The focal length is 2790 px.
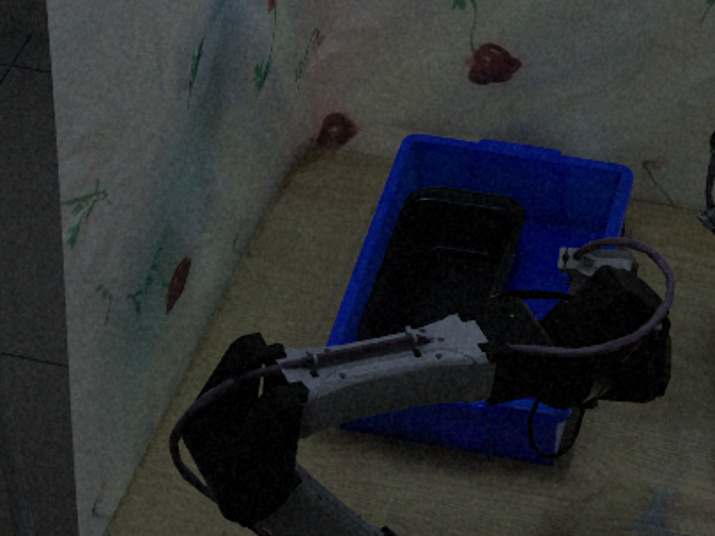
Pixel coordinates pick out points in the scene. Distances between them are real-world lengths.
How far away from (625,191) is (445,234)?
0.201m

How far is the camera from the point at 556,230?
2968 mm

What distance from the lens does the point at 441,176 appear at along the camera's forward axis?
2976 mm

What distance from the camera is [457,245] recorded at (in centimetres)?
295.1

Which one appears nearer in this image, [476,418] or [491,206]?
[476,418]

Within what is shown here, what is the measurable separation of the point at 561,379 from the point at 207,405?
0.297 metres

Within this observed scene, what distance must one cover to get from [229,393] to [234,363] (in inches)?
1.57

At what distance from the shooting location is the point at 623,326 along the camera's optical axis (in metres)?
2.332

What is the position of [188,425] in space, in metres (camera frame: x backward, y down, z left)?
(-2.281, 0.129, 0.138)

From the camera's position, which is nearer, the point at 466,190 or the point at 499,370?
the point at 499,370

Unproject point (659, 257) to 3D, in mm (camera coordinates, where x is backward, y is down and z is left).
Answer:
(-2343, -9, -254)

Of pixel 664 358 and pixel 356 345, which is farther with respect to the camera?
pixel 664 358

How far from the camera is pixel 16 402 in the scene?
386.0cm

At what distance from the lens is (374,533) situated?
240.5 centimetres

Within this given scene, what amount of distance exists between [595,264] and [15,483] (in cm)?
55.8

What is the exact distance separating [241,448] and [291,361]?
0.080 metres

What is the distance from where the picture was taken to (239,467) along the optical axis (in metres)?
2.216

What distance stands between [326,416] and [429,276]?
0.694m

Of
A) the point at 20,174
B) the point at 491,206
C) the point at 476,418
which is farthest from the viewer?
the point at 20,174

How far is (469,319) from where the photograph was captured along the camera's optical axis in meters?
2.306

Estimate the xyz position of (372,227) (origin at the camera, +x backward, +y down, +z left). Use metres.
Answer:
(-2.857, -0.042, -0.015)

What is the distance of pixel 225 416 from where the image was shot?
7.438 ft

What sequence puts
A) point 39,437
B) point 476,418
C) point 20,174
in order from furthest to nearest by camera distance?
1. point 20,174
2. point 39,437
3. point 476,418
